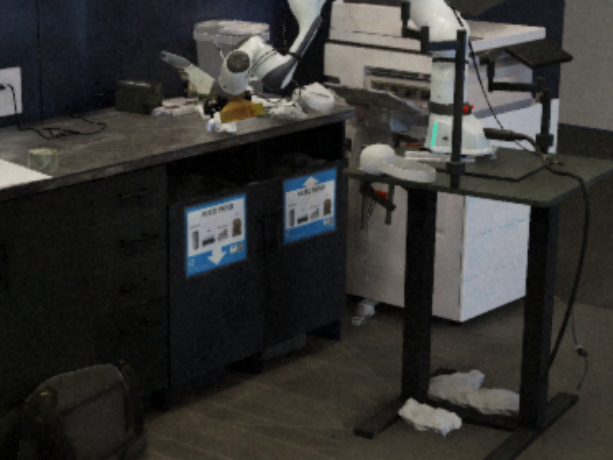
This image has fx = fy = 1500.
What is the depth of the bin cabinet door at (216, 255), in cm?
504.2
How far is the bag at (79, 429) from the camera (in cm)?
448.8
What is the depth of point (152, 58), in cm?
530.4
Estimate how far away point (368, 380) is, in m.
5.094
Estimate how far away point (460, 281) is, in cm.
550.7
